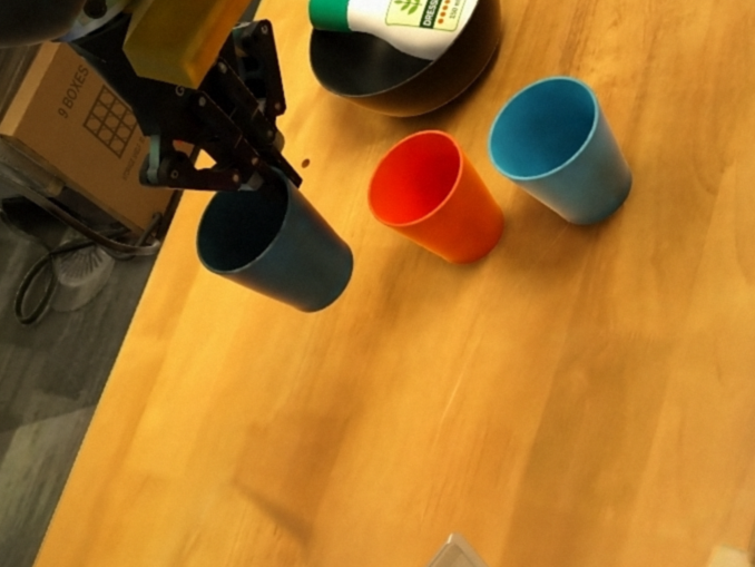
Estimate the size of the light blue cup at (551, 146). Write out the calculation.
Actual span ≈ 10.4 cm
Opposite edges: (524, 88), (588, 223)
Apparent span = √((588 - 524)² + (223 - 88)²) = 149 px
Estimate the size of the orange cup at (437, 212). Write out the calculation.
Actual span ≈ 10.4 cm
Opposite edges: (393, 146), (471, 262)
Apparent span = √((471 - 393)² + (262 - 146)²) = 140 px
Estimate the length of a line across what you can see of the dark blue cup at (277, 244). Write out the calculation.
Actual span ≈ 6.9 cm
Opposite edges: (235, 282), (316, 210)
Apparent span = √((316 - 235)² + (282 - 210)²) = 108 px
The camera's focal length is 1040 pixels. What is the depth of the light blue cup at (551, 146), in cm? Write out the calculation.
Distance = focal length × actual span / apparent span = 1040 × 10.4 / 149 = 72.6 cm
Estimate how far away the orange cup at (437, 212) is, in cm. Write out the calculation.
Distance = focal length × actual span / apparent span = 1040 × 10.4 / 140 = 77.3 cm
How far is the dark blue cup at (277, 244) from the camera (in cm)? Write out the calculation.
Distance = focal length × actual span / apparent span = 1040 × 6.9 / 108 = 66.4 cm
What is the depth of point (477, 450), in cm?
70.4
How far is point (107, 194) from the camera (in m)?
2.189
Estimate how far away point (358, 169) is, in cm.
89.3
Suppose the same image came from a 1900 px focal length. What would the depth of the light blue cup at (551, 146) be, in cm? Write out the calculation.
Distance = focal length × actual span / apparent span = 1900 × 10.4 / 149 = 132.6 cm
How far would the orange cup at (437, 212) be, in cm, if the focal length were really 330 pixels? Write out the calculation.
Distance = focal length × actual span / apparent span = 330 × 10.4 / 140 = 24.5 cm
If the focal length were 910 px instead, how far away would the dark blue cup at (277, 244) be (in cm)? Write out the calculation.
Distance = focal length × actual span / apparent span = 910 × 6.9 / 108 = 58.1 cm
